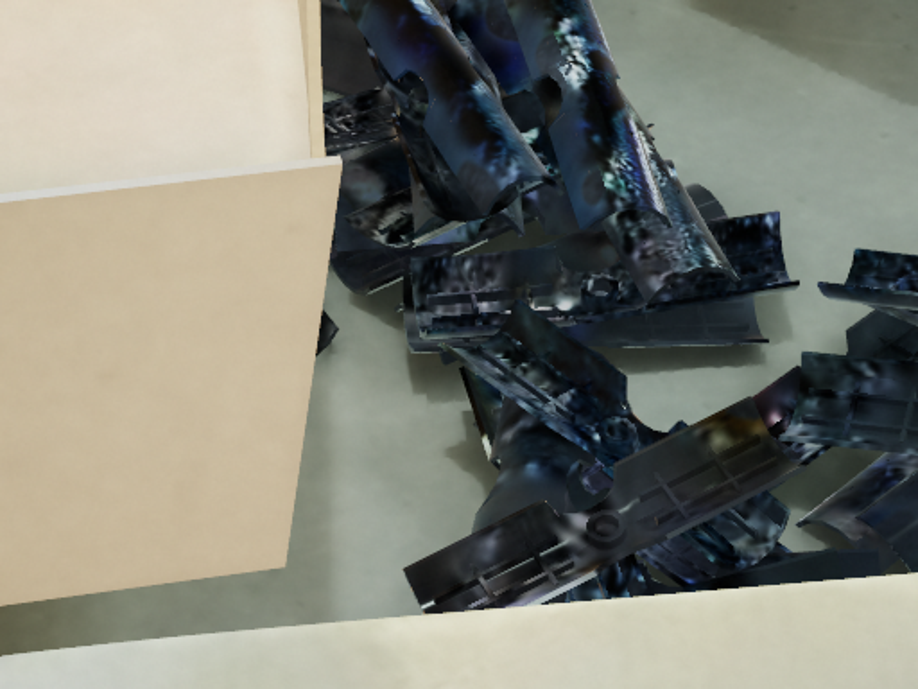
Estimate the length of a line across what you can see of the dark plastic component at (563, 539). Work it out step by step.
Actual span ≈ 11.8 cm
Opposite edges: (421, 610), (772, 436)
Apparent span = √((772 - 421)² + (610 - 436)²) = 392 px
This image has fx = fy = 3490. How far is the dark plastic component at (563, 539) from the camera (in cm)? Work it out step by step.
Distance = focal length × actual span / apparent span = 3490 × 11.8 / 392 = 105.1 cm
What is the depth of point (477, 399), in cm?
111.0
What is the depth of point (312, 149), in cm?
89.8
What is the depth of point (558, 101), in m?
1.157
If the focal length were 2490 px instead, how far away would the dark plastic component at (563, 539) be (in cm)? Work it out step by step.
Distance = focal length × actual span / apparent span = 2490 × 11.8 / 392 = 75.0 cm
